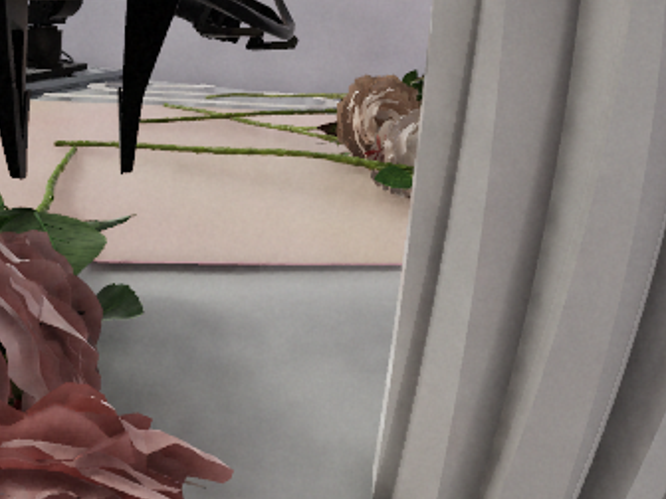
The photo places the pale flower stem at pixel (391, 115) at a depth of 18.1 inches.
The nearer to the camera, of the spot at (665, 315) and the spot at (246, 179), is the spot at (665, 315).
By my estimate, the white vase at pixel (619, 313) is 3.7 inches from the camera.
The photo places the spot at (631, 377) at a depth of 4.1 inches.
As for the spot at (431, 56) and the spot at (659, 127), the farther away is the spot at (431, 56).
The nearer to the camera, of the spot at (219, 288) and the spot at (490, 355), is the spot at (490, 355).
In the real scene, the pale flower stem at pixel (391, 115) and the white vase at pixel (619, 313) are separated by 15.0 inches, point to point.
